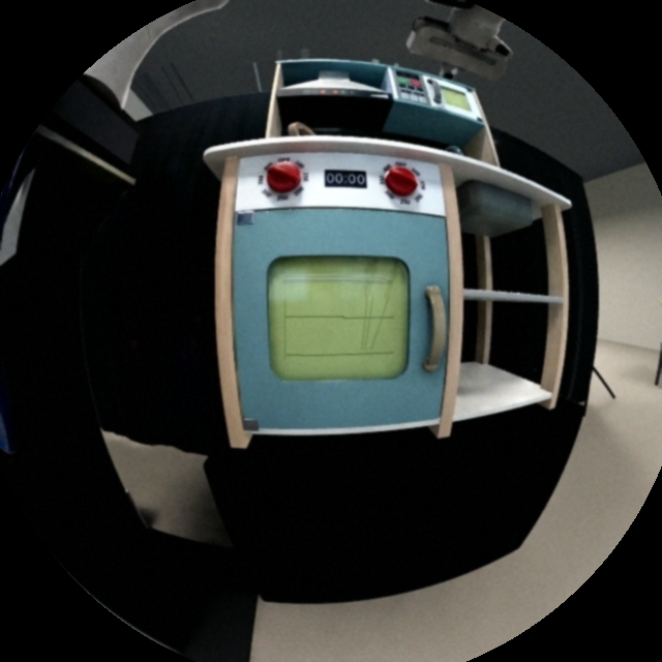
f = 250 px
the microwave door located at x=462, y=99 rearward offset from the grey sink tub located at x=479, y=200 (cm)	8
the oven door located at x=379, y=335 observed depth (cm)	28
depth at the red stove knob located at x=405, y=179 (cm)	23
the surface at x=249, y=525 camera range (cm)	24
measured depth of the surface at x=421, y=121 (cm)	40
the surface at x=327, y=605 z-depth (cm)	28
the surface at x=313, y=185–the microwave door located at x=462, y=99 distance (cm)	55
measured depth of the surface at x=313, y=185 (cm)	24
